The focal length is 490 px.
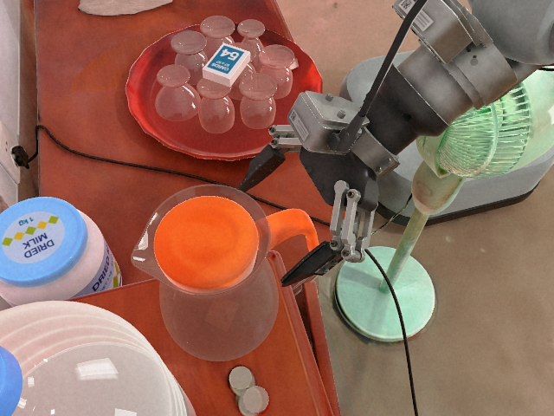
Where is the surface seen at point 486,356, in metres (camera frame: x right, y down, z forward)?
(0.592, 0.419, 1.384)

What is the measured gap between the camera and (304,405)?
1.659ft

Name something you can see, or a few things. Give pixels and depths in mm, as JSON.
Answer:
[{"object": "clear pitcher", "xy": [229, 336], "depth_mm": 462}, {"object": "card box", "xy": [221, 71], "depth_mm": 832}, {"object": "clear glasses", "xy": [175, 76], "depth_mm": 874}, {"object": "clear glass", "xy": [216, 100], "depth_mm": 852}]

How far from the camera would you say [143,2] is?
3.596 ft

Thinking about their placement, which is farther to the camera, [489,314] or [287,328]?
[489,314]

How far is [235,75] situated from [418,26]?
1.870 feet

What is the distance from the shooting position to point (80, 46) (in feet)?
3.35

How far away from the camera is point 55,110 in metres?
0.92

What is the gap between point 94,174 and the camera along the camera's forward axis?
2.761 ft

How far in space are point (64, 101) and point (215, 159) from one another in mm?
324

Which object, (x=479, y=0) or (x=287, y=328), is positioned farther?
(x=287, y=328)

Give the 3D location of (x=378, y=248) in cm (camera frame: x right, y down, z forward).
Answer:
(31.8, 12.6, 153.3)

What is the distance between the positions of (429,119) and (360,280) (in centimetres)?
115.3

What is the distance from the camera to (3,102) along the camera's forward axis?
3.105 feet

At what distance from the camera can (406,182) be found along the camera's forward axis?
139.6 centimetres

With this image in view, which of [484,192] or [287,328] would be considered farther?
[484,192]

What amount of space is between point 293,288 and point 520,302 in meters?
1.03

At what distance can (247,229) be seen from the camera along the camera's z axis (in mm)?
417
